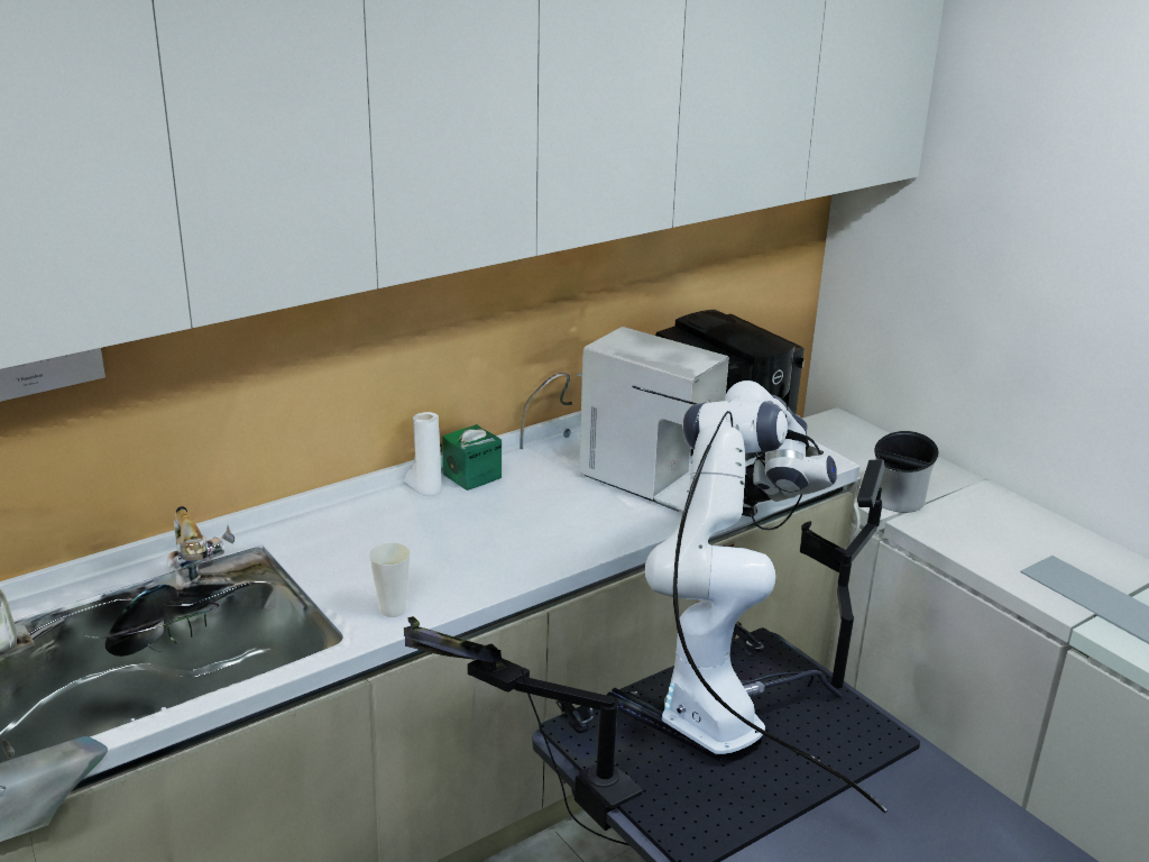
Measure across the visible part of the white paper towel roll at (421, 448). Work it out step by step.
Physical size ≈ 22.0 cm
Edges: (420, 413), (423, 495)
Apparent size = √((423 − 420)² + (495 − 413)²) = 82 px
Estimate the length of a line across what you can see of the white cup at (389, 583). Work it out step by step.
Physical size ≈ 16.2 cm
Edges: (389, 543), (389, 617)
Apparent size = 617 − 543 = 74 px
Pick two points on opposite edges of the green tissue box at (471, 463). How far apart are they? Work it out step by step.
Physical size ≈ 17.3 cm
Edges: (471, 426), (471, 489)
Apparent size = 489 − 426 = 63 px
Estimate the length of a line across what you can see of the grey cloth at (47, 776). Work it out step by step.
Physical size ≈ 11.1 cm
Edges: (39, 751), (58, 807)
Apparent size = √((58 − 39)² + (807 − 751)²) = 59 px
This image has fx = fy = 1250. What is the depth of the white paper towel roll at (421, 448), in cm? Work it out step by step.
Distance = focal length × physical size ÷ apparent size = 1250 × 22.0 ÷ 82 = 335.4 cm
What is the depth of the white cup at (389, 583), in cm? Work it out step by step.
Distance = focal length × physical size ÷ apparent size = 1250 × 16.2 ÷ 74 = 273.6 cm
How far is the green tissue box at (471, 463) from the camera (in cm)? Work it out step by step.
Distance = focal length × physical size ÷ apparent size = 1250 × 17.3 ÷ 63 = 343.3 cm
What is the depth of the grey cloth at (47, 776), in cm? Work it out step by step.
Distance = focal length × physical size ÷ apparent size = 1250 × 11.1 ÷ 59 = 235.2 cm
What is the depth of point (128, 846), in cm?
248.8
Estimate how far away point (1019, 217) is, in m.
3.372
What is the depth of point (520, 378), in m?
3.432
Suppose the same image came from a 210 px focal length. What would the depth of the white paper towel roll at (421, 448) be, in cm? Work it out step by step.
Distance = focal length × physical size ÷ apparent size = 210 × 22.0 ÷ 82 = 56.3 cm
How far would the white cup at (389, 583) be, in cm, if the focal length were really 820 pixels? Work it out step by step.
Distance = focal length × physical size ÷ apparent size = 820 × 16.2 ÷ 74 = 179.5 cm
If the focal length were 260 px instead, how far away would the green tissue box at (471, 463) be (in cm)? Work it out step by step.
Distance = focal length × physical size ÷ apparent size = 260 × 17.3 ÷ 63 = 71.4 cm
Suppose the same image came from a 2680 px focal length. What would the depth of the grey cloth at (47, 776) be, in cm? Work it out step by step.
Distance = focal length × physical size ÷ apparent size = 2680 × 11.1 ÷ 59 = 504.2 cm
